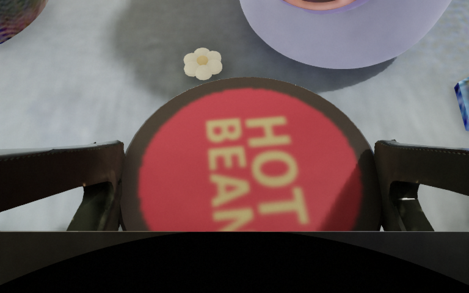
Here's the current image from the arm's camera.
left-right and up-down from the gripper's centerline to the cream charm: left 15 mm, up 11 mm
